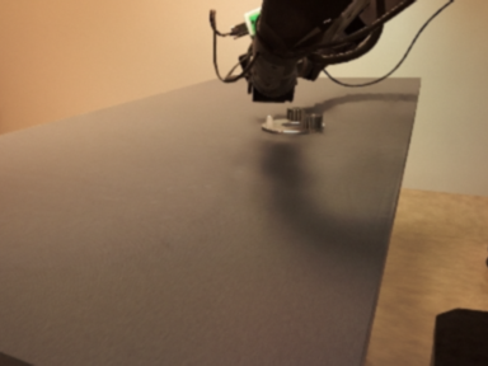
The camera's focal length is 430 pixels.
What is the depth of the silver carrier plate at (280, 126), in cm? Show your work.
Actual size ≈ 11.7 cm
Opposite edges: (264, 123), (317, 132)
Size in the image = √((317 − 264)² + (132 − 123)²) = 54 px
Depth = focal length × actual size ÷ size in the image = 430 × 11.7 ÷ 54 = 93.2 cm
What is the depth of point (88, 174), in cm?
69.5
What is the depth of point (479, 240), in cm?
227.6
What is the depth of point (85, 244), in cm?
46.1
